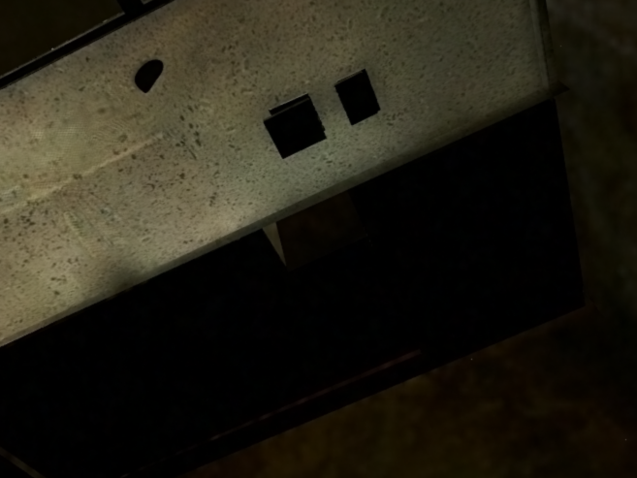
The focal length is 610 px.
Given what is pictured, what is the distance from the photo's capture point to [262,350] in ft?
6.241

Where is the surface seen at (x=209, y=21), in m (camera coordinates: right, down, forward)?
(-0.228, -0.455, 1.288)

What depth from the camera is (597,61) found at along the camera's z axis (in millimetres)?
1303

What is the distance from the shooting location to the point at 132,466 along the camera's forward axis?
2127 mm

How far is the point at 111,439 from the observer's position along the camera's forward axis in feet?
6.617

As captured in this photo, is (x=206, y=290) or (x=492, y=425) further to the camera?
(x=492, y=425)

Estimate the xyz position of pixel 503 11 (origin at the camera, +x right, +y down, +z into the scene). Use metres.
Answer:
(0.417, -0.513, 1.404)

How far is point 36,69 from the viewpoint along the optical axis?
1.263 meters

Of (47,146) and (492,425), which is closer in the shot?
(47,146)

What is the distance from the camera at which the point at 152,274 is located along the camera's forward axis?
1.626 metres

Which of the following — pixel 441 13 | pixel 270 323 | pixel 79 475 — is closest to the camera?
pixel 441 13

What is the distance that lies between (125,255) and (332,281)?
0.585 metres

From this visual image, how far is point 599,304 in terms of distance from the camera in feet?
6.555

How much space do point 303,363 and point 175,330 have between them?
444 mm

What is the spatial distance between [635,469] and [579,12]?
1186 millimetres

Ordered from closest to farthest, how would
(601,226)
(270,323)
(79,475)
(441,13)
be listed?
1. (441,13)
2. (601,226)
3. (270,323)
4. (79,475)

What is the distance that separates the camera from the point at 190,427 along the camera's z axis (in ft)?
6.752

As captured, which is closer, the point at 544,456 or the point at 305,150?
the point at 305,150

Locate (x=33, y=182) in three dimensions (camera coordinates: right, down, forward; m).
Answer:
(-0.671, -0.132, 1.425)

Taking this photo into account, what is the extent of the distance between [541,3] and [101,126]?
1034 mm

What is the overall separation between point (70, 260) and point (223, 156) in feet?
1.627

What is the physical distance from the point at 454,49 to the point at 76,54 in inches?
32.96

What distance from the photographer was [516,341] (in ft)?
6.771
